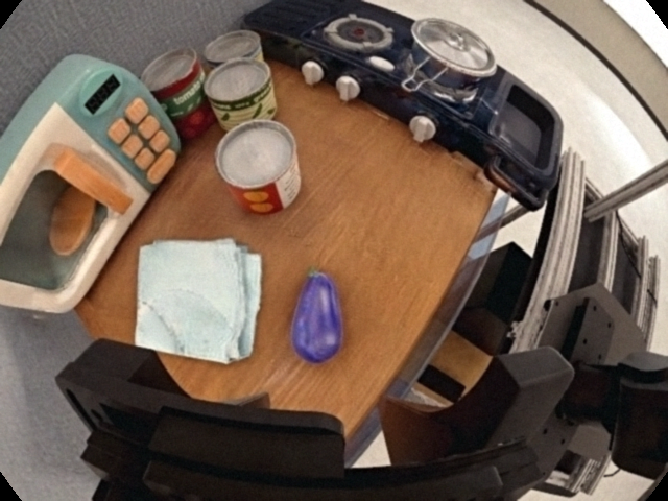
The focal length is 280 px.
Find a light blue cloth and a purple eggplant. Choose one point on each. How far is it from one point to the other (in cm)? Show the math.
Light blue cloth: pixel (175, 316), depth ≈ 21.2 cm
Purple eggplant: pixel (318, 302), depth ≈ 19.6 cm
Gap across the image ≈ 13.1 cm
Depth gap = 21.2 − 19.6 = 1.6 cm
Total distance = √(gap across the image² + depth gap²) = √(13.1² + 1.6²) = 13.2 cm
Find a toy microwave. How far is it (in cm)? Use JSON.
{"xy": [101, 160], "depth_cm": 15.8}
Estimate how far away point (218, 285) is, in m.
0.221
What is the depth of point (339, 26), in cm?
27.0
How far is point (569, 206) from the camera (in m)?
0.278
